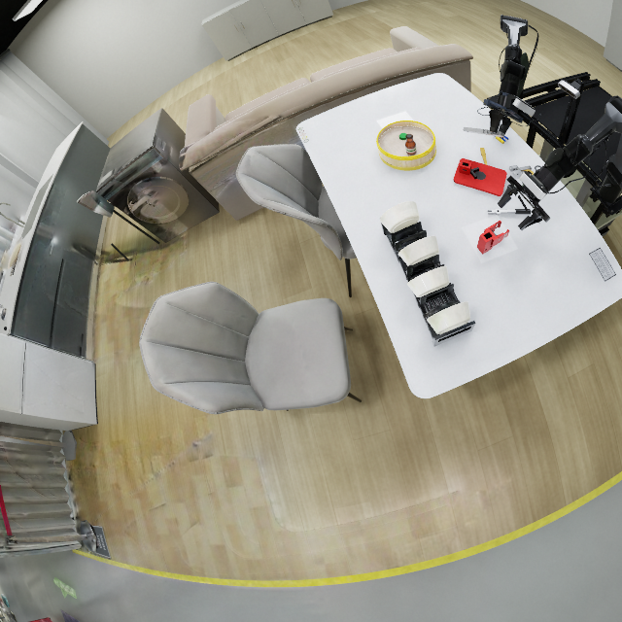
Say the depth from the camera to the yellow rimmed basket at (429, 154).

Close to 90.8 centimetres.

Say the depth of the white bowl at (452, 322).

Close to 67.4 centimetres.

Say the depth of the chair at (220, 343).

Close to 116.4 centimetres.

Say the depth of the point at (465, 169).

Close to 86.9 centimetres.

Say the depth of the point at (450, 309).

Close to 67.3 centimetres.

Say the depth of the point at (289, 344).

Close to 121.5 centimetres.

